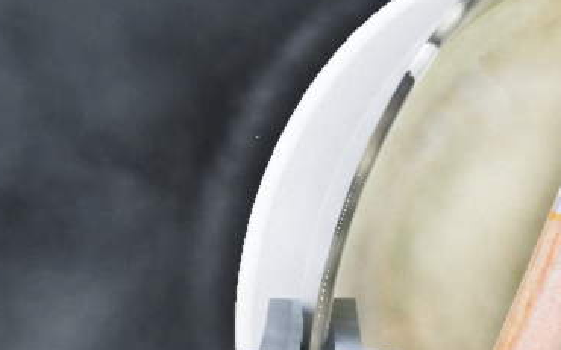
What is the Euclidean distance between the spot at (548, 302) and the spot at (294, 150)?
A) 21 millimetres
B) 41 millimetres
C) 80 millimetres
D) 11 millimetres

C) 80 millimetres

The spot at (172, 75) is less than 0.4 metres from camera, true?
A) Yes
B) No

A) Yes

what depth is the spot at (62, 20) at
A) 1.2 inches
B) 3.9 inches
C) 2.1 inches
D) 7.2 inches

D) 7.2 inches

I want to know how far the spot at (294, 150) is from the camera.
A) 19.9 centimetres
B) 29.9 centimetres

A) 19.9 centimetres

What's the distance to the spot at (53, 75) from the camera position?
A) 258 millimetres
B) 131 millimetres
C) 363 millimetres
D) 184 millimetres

D) 184 millimetres

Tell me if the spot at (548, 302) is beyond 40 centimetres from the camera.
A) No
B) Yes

A) No

